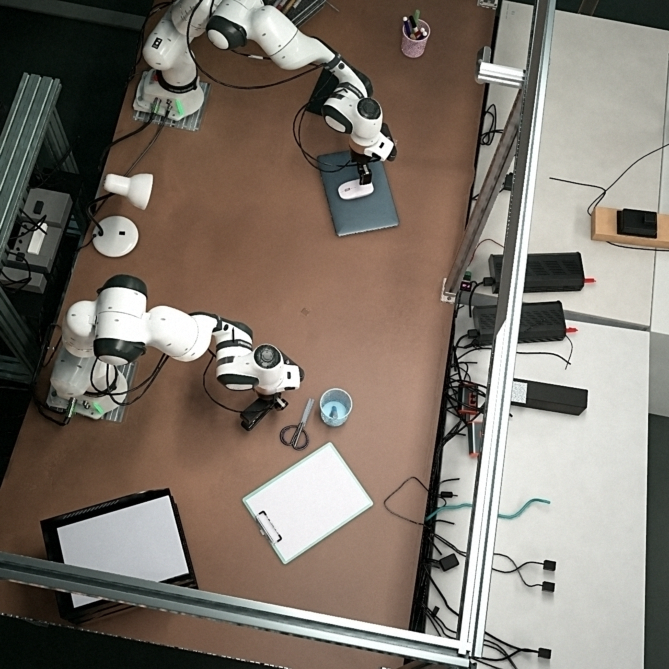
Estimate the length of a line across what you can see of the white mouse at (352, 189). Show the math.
True size ≈ 11.6 cm
Opposite edges: (338, 193), (372, 184)
Apparent size = √((372 − 338)² + (193 − 184)²) = 35 px
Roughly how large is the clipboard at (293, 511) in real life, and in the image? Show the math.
True size ≈ 31.7 cm
Opposite edges: (261, 533), (351, 472)
Apparent size = √((351 − 261)² + (533 − 472)²) = 109 px
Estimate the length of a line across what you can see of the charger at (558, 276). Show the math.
True size ≈ 12.4 cm
Opposite edges: (558, 253), (559, 291)
Apparent size = √((559 − 558)² + (291 − 253)²) = 38 px
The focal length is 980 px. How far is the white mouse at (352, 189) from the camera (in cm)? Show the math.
Depth = focal length × true size / apparent size = 980 × 11.6 / 35 = 324.8 cm
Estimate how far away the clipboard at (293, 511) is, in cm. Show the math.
Depth = focal length × true size / apparent size = 980 × 31.7 / 109 = 285.0 cm
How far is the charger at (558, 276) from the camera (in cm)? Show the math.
Depth = focal length × true size / apparent size = 980 × 12.4 / 38 = 319.8 cm
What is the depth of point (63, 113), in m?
4.146
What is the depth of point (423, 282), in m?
3.129
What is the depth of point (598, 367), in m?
3.064
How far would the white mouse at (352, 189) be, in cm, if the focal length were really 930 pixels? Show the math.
Depth = focal length × true size / apparent size = 930 × 11.6 / 35 = 308.2 cm
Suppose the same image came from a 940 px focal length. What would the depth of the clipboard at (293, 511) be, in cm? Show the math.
Depth = focal length × true size / apparent size = 940 × 31.7 / 109 = 273.4 cm
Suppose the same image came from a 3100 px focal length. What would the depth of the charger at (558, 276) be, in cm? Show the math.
Depth = focal length × true size / apparent size = 3100 × 12.4 / 38 = 1011.6 cm
